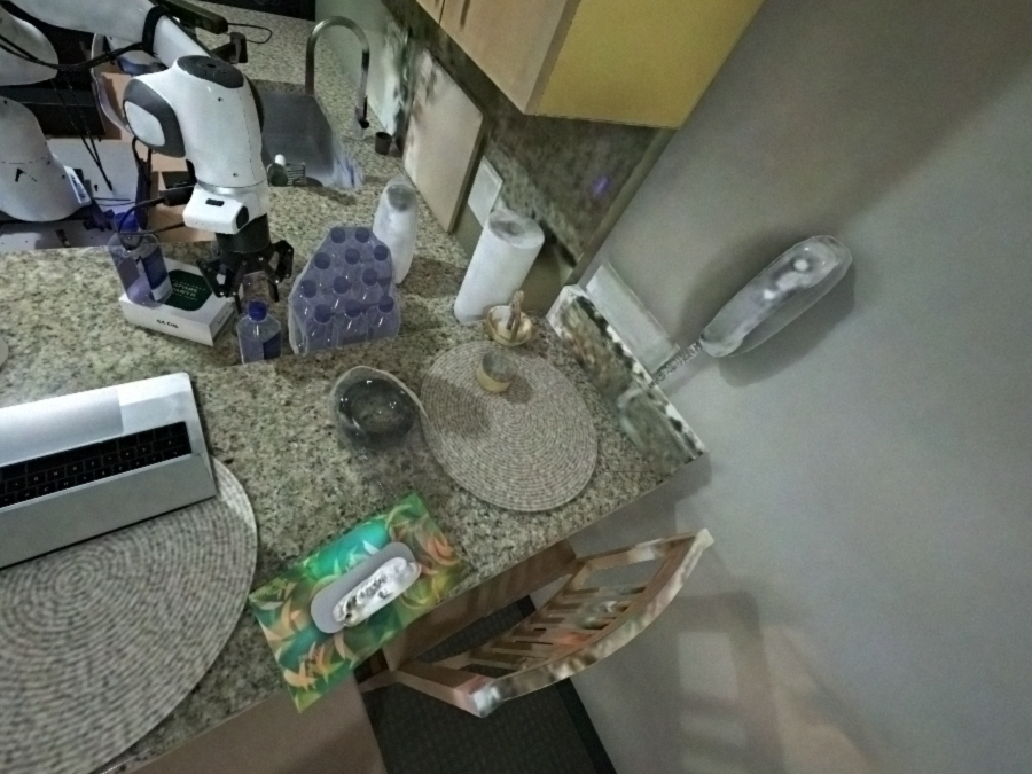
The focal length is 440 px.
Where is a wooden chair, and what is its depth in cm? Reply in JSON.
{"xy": [471, 607], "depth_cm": 91.0}
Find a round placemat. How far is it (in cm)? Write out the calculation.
Pixel: (533, 416)
Endpoints: (477, 341), (548, 510)
Span in the image = √((548 − 477)² + (510 − 341)²) = 183 px
True span ≈ 36.8 cm
Depth = focal length × true span / span in the image = 440 × 36.8 / 183 = 88.5 cm
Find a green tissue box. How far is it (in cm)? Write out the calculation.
Pixel: (313, 642)
Endpoints: (323, 549), (385, 644)
Span in the image = √((385 − 323)² + (644 − 549)²) = 113 px
True span ≈ 12.9 cm
Depth = focal length × true span / span in the image = 440 × 12.9 / 113 = 50.2 cm
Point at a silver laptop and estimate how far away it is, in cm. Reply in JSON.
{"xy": [123, 447], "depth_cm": 60.8}
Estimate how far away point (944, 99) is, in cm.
49.3
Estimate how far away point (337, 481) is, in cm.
68.4
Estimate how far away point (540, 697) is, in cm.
142.2
